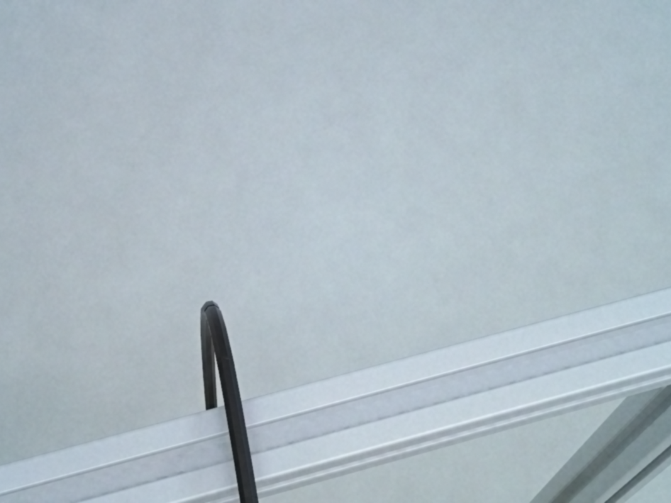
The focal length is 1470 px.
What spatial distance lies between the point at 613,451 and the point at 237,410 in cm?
23.0

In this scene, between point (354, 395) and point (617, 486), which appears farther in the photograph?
point (617, 486)

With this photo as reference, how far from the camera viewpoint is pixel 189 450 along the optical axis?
0.346 metres

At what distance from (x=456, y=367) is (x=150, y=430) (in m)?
0.074

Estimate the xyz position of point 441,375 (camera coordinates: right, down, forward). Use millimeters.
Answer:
(25, 30, 351)

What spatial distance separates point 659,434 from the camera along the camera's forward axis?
1.493ft

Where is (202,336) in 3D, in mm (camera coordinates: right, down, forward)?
(-39, 25, 435)

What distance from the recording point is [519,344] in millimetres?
354

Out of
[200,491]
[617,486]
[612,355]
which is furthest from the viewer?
[617,486]

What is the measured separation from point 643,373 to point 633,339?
0.040 feet

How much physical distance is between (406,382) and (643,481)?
20.8cm

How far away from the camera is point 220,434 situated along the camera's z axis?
13.46 inches

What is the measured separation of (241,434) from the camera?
32.7 cm

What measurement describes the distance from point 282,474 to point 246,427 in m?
0.014

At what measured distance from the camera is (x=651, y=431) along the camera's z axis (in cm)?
46.1

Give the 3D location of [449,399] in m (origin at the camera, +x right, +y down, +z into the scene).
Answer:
(0.028, 0.036, 0.355)

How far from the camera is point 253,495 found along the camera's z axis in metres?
0.320

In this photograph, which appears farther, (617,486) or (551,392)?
(617,486)

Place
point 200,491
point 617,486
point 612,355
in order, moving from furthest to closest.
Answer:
point 617,486 → point 612,355 → point 200,491

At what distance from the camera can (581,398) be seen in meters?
0.364

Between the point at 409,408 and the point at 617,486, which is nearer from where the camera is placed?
the point at 409,408

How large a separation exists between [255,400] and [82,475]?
4.3 centimetres

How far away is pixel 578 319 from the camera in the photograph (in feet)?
1.174
